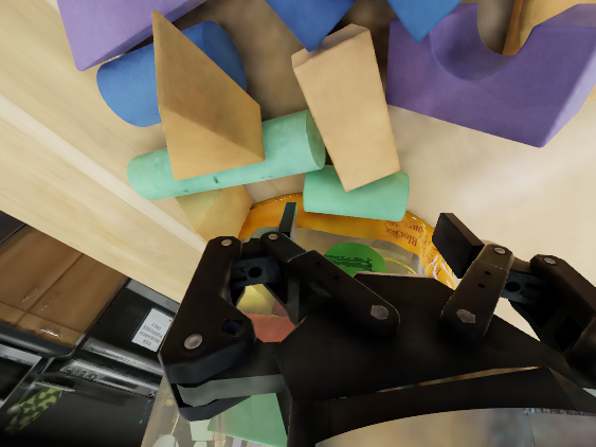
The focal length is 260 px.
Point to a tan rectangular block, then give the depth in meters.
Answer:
(347, 91), 0.128 meters

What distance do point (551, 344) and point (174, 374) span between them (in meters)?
0.13

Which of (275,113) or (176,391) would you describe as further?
(275,113)

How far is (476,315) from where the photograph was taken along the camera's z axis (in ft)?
0.23

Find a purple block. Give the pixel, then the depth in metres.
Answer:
(516,95), 0.089 metres

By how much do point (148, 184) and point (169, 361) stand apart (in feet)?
0.59

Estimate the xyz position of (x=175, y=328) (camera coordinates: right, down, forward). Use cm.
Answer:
(-3.2, 2.8, 7.1)

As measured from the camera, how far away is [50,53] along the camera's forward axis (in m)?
0.19

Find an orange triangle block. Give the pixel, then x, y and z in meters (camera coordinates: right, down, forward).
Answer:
(217, 123), at (-0.036, -0.046, 0.125)

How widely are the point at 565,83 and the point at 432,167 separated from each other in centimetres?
11.5

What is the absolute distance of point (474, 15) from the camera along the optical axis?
11.5 centimetres

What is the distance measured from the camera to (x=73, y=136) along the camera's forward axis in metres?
0.24

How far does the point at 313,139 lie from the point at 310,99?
1.49 inches

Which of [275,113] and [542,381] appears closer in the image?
[542,381]

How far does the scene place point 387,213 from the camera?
181 mm

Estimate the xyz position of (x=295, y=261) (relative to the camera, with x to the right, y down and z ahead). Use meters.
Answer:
(0.000, 0.014, 0.092)

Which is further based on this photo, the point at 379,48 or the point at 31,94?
the point at 31,94

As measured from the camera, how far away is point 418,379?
0.197ft

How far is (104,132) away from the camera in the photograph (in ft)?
0.76

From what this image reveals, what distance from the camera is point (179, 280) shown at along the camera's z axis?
0.41 meters
